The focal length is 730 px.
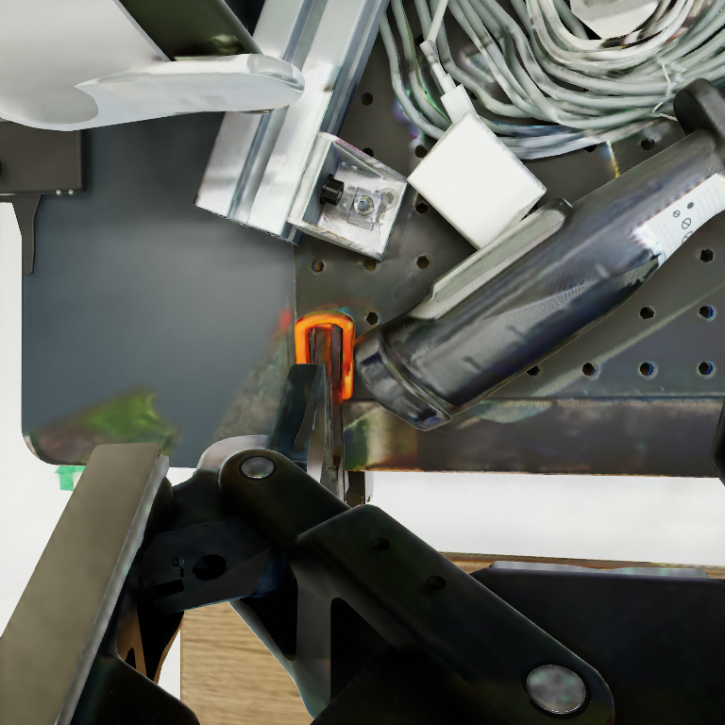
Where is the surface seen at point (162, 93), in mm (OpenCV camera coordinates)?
(-62, -83, 226)

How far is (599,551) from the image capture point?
108.9 cm

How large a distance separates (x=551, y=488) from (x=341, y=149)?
879 mm

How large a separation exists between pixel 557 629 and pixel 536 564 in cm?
1.3

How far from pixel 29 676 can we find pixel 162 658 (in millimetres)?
39

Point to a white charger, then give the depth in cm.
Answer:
(495, 177), 30.6 cm

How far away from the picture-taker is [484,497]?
1102mm

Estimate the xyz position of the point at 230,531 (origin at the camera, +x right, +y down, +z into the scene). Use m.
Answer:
(-0.020, 0.026, 0.111)

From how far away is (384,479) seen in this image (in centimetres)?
111.6

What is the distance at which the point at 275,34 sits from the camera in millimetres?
301

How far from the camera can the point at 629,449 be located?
0.34 metres

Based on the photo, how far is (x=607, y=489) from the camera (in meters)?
1.08

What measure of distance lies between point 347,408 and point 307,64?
6.17 inches

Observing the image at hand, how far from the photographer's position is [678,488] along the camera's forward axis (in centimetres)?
107.3

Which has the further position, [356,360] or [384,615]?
[356,360]

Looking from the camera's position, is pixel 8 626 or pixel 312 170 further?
pixel 312 170

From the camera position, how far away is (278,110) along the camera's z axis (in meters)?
0.32

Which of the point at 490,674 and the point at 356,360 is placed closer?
the point at 490,674
